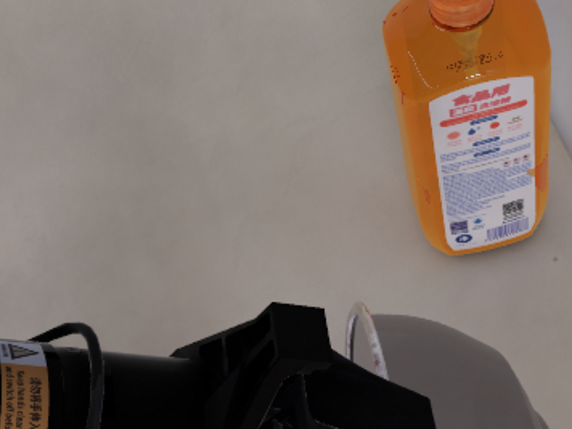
**Question:** How far are the point at [208, 132] and the orange soap bottle at [476, 187] from each other?
**Answer:** About 24.9cm.

**Question:** Report the point-to-point distance between the point at [404, 254] and the point at [404, 278].
**Answer:** About 1.9cm.

**Question:** Estimate the true distance between the point at [367, 132] and the point at [29, 172].
**Answer:** About 26.2cm.

**Question:** Camera distance of the point at [310, 217]?
**Answer:** About 93.0cm.

**Question:** please estimate depth for the orange soap bottle at [476, 187]
**Answer:** About 81.9cm.

**Question:** What distance separates the point at [404, 278] from the camera?
**Answer:** About 89.1cm.

**Question:** Kindly provide the distance between the point at [36, 310] and the point at [310, 217].
**Answer:** About 21.1cm.

**Question:** Tell me how far into the scene the point at [404, 254] sits, measured from the camera.
**Answer:** About 90.1cm.

